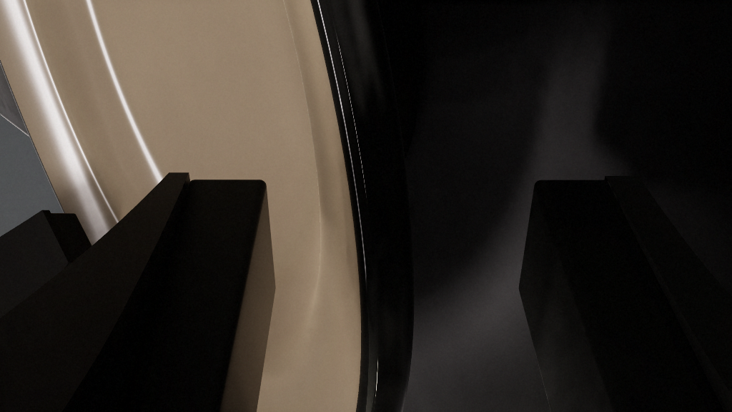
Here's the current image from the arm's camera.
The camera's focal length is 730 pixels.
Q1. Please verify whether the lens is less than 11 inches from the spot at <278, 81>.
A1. Yes.

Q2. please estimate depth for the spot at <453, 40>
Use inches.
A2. 5.7 inches.

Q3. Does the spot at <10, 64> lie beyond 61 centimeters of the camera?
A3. No.

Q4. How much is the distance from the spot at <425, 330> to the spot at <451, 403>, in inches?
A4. 0.8 inches.

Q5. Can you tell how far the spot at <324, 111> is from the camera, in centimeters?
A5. 9.8 centimeters.

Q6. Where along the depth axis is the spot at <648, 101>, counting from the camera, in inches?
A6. 4.5 inches.

